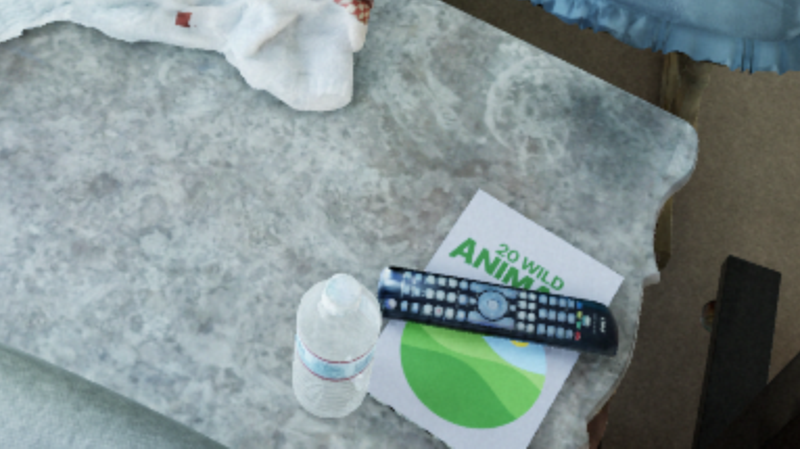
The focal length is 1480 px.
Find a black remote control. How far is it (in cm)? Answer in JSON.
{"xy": [479, 305], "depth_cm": 126.6}
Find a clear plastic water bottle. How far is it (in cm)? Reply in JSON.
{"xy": [328, 362], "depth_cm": 110.9}
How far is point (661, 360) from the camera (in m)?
1.938
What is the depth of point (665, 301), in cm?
198.8
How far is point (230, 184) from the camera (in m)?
1.330
